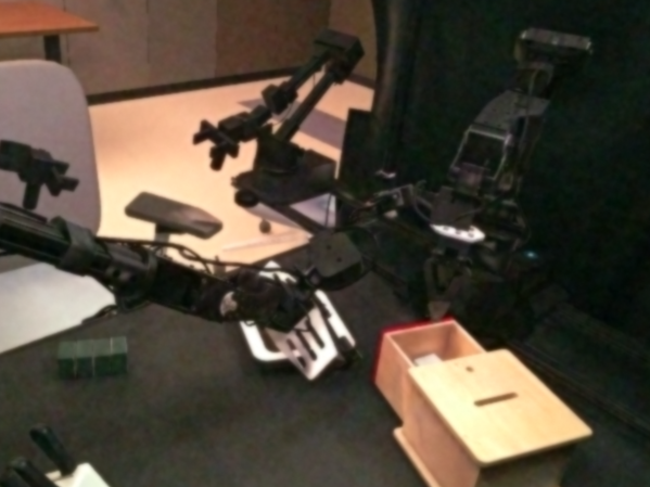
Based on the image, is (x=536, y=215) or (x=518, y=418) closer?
(x=518, y=418)

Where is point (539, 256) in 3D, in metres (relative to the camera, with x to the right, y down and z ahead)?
(0.378, 0.023, 1.152)

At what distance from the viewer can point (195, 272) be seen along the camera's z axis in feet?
1.82

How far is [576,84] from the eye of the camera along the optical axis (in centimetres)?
110.3

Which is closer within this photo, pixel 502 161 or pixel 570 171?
pixel 502 161

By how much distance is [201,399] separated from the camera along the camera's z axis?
2.721 ft

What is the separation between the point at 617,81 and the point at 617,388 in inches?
19.35

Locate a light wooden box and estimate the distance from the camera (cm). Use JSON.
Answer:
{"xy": [473, 453], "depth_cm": 66.7}

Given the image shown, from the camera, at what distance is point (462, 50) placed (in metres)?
1.12

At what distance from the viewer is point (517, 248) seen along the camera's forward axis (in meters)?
1.00

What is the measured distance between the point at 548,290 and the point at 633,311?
14.1cm

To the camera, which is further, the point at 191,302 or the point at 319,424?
the point at 319,424

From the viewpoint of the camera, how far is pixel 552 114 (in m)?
1.13

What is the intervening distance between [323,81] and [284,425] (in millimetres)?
813

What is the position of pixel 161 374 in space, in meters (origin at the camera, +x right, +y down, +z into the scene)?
(-0.231, 0.184, 0.860)

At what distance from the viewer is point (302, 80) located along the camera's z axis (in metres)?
1.31

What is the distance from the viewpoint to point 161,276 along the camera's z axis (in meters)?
0.53

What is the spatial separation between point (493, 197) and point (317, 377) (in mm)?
501
